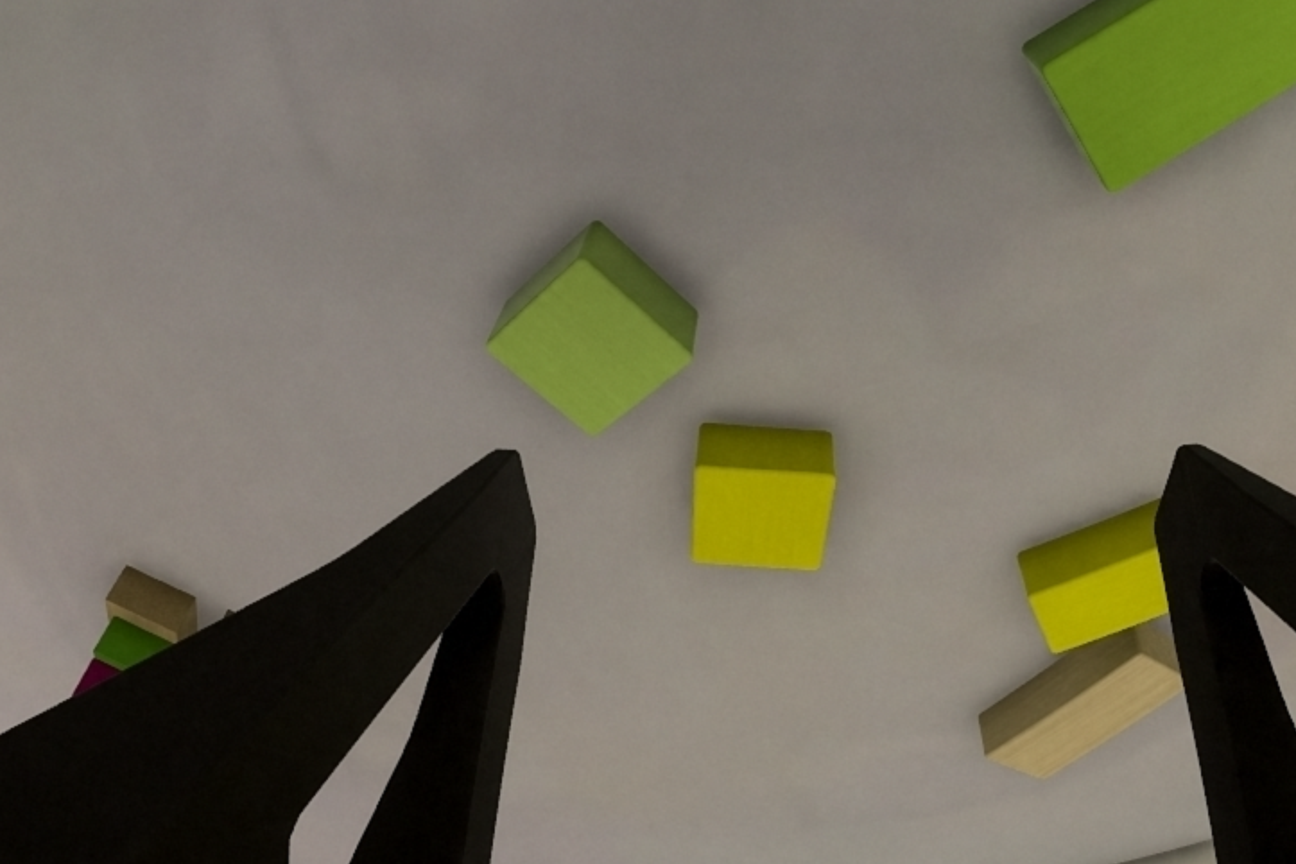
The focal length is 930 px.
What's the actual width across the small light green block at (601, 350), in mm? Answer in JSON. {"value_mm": 31}
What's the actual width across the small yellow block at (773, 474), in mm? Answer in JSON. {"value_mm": 28}
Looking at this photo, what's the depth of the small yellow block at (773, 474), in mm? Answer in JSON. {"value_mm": 181}
